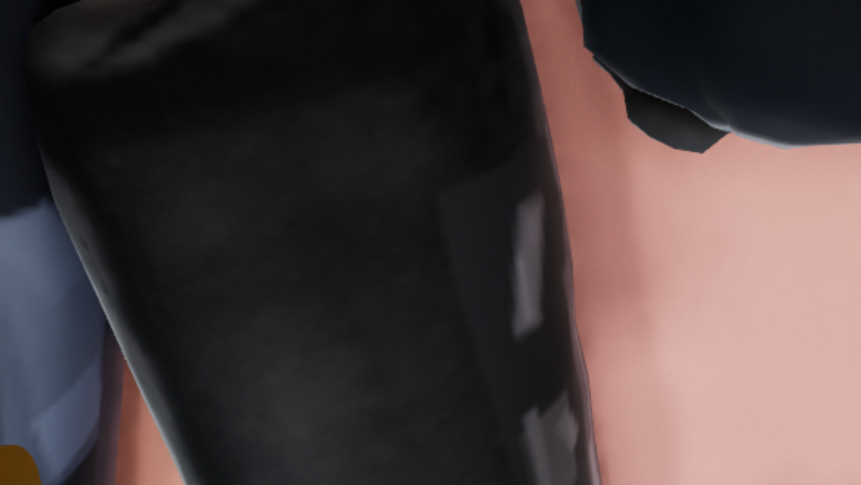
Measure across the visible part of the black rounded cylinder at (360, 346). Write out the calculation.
Actual span ≈ 7.3 cm
Edge pixels: (142, 393), (574, 301)
Span in the image = √((574 - 142)² + (393 - 301)²) = 442 px
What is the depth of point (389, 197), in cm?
12.8
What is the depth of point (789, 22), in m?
0.117
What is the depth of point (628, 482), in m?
0.206
